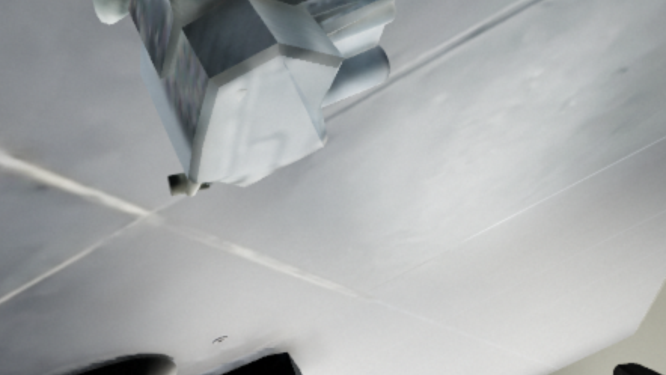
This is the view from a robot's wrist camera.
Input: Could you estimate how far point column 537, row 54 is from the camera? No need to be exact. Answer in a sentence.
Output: Along the camera's viewing axis, point column 537, row 54 is 46 centimetres out.
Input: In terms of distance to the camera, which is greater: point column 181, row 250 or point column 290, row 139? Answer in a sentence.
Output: When point column 181, row 250 and point column 290, row 139 are compared by camera distance, the farther is point column 181, row 250.
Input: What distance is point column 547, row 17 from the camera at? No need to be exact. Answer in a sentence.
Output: Judging by eye, point column 547, row 17 is 42 centimetres from the camera.
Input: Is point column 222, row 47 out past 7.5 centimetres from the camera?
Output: yes
